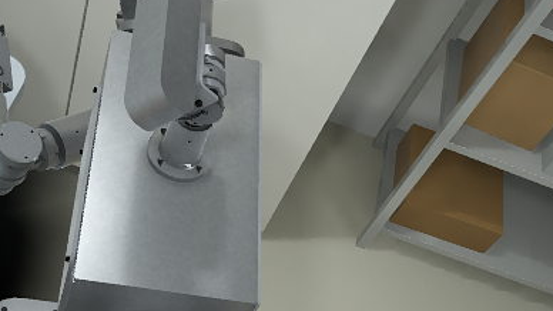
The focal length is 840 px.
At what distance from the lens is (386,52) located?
8.186ft

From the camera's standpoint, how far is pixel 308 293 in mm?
2351

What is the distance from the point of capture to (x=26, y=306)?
165.3 centimetres

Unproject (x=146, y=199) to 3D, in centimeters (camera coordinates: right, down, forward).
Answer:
(-12.7, 4.2, 82.2)

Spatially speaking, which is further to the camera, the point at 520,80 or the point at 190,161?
the point at 520,80

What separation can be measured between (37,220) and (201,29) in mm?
1593

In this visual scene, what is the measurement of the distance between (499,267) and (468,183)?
266 mm

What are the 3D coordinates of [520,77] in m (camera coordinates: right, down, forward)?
(0.584, -0.185, 2.007)

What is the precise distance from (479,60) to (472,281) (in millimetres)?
752

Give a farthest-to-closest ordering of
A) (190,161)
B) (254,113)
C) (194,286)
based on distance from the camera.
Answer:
1. (254,113)
2. (190,161)
3. (194,286)

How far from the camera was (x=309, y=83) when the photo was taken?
189.7 cm

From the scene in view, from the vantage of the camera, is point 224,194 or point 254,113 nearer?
point 224,194

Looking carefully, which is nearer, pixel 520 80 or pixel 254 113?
pixel 254 113

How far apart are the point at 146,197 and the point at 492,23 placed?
155.5 centimetres

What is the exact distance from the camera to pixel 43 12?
1.895 m

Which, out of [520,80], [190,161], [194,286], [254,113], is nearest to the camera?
[194,286]

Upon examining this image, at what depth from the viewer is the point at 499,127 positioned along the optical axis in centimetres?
214.1

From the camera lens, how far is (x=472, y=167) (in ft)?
8.256

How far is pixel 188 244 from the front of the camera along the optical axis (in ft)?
2.647

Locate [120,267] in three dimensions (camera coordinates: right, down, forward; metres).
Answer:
(-0.143, 0.102, 0.770)

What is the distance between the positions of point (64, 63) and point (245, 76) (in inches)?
45.45

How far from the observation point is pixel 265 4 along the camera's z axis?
175.3cm

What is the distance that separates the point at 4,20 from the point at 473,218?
1.363 meters
